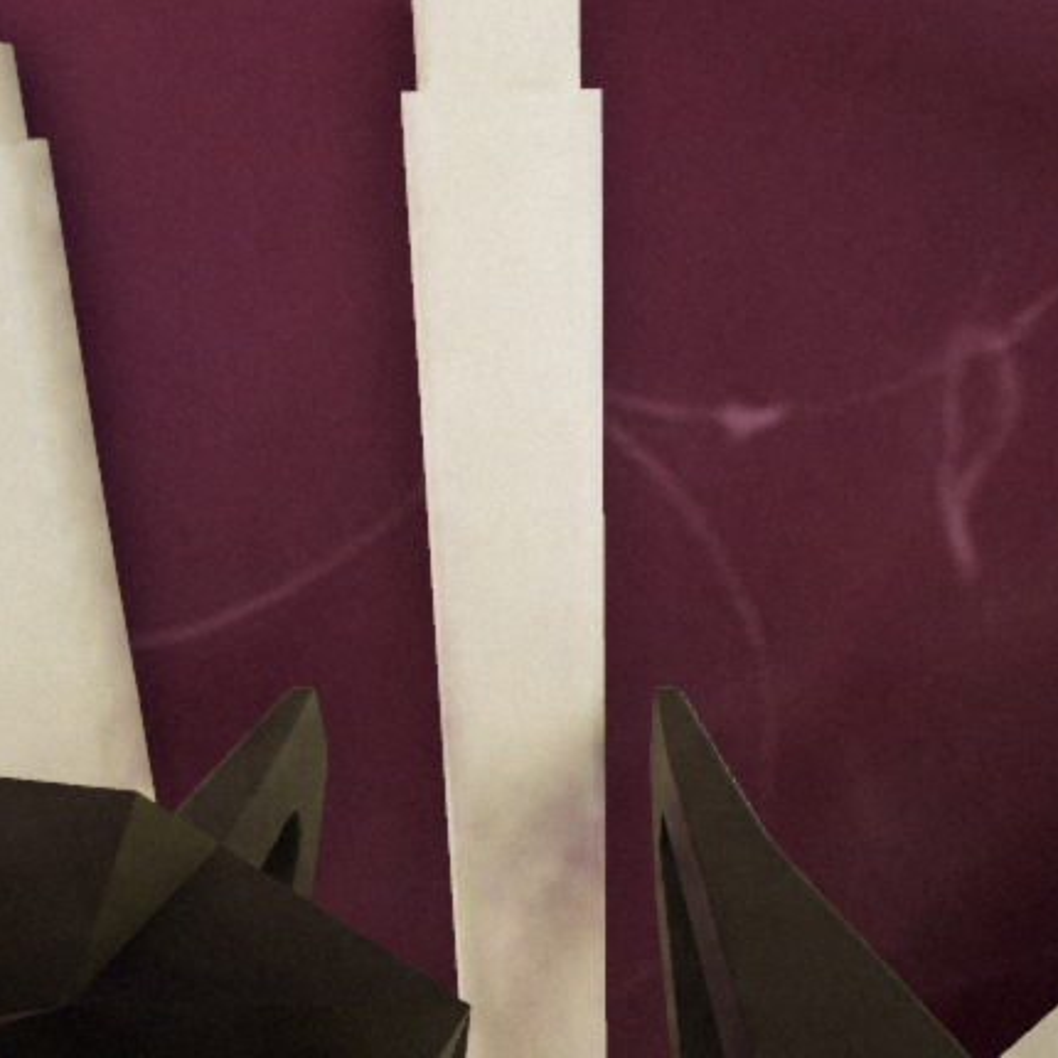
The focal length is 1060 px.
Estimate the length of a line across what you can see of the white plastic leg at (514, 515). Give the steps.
True size ≈ 2.0 cm
Opposite edges: (428, 517), (602, 513)
Size in the image = sqrt((602 - 428)^2 + (517 - 513)^2) = 174 px
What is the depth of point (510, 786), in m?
0.14
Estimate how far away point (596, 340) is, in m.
0.12
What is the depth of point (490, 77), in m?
0.11
